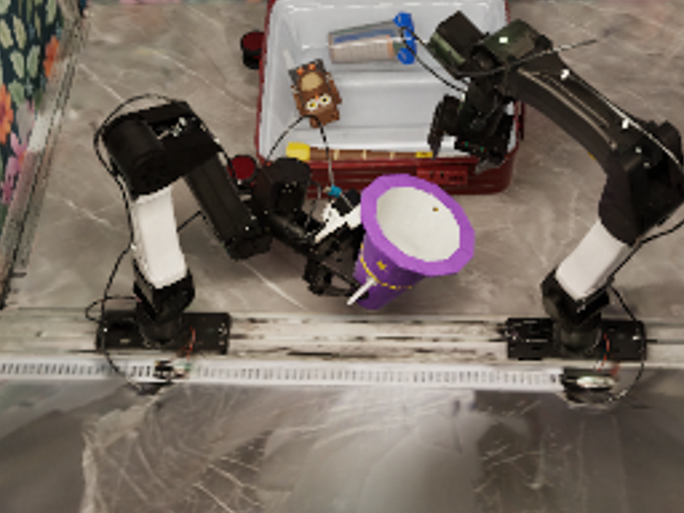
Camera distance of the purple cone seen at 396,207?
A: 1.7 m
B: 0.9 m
A: 1.7 m
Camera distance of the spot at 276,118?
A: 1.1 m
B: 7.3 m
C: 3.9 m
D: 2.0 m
D: 2.0 m
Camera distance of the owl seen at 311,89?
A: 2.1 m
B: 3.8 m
A: 2.1 m
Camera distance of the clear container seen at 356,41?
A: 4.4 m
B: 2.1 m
B: 2.1 m
